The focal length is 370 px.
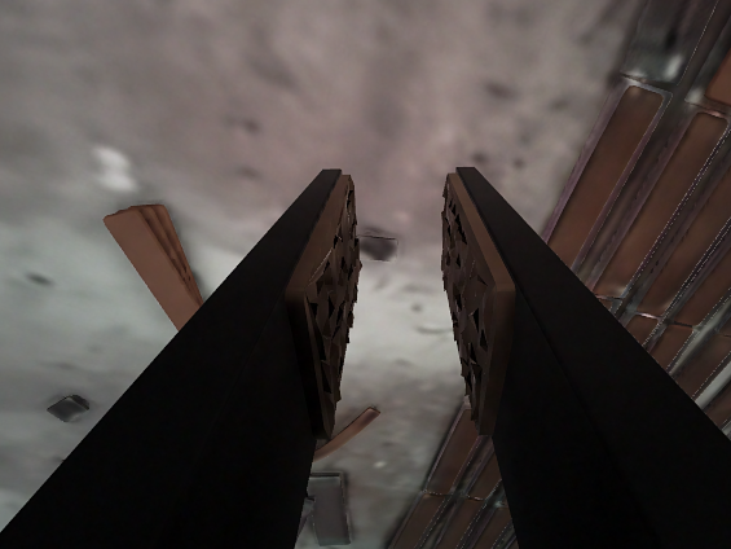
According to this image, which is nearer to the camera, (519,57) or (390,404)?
(519,57)

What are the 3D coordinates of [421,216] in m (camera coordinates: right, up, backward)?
(0.019, 0.019, -0.120)

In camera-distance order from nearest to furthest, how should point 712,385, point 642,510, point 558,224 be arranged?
1. point 642,510
2. point 558,224
3. point 712,385

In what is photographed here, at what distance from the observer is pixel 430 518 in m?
0.206

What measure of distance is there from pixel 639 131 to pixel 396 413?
14.3 centimetres

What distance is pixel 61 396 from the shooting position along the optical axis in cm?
17.3

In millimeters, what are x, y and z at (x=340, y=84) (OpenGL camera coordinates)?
(-6, 53, -103)

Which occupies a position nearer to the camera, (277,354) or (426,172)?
(277,354)

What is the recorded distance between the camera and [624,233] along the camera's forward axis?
0.116m

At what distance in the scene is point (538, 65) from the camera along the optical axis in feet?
0.311

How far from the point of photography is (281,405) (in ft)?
0.125

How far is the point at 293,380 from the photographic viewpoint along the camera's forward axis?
0.042 meters

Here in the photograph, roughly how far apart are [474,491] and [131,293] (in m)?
0.185

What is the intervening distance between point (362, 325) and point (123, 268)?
0.086 metres

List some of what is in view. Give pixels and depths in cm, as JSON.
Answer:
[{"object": "dark rectangular strip", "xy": [326, 517], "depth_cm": 20.8}, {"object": "small dark rectangular block", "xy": [369, 250], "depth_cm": 12.5}, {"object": "loose brown strip", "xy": [343, 434], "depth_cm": 17.3}]

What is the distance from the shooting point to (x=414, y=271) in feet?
0.428

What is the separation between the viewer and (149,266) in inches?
5.11

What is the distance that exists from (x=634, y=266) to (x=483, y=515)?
0.167 metres
